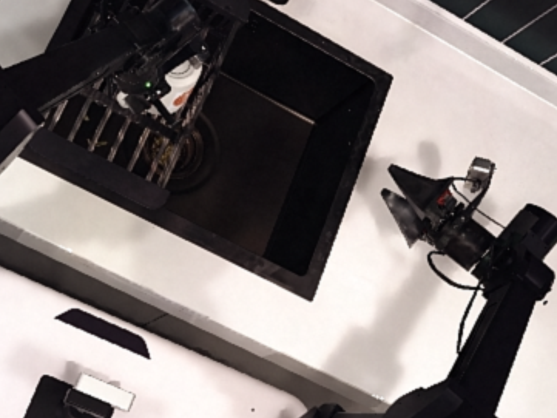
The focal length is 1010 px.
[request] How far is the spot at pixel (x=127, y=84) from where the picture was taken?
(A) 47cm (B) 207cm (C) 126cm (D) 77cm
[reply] C
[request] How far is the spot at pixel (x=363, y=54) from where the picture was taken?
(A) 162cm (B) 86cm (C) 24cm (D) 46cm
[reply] A
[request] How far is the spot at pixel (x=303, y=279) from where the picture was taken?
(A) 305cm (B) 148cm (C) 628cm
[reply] B
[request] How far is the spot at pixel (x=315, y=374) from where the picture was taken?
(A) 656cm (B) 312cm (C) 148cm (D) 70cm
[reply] C
